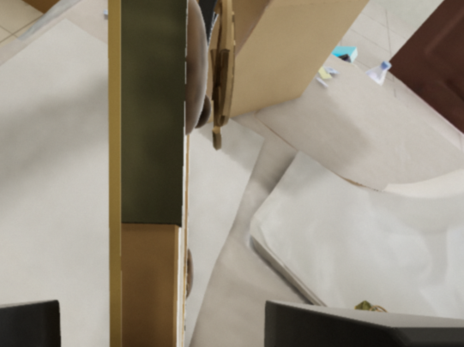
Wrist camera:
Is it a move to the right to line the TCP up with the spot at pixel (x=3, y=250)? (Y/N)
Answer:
N
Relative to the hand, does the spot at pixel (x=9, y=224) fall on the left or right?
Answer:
From what I can see, left.
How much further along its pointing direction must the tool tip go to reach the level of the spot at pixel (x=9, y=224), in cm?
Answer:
37.1 cm forward.
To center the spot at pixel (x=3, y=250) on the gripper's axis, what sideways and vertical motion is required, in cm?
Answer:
Go 17.6 cm left and 9.4 cm down.
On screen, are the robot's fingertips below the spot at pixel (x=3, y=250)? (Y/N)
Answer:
Y.
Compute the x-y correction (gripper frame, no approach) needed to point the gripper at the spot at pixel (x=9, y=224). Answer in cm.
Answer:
It's 17.7 cm left and 7.5 cm down.
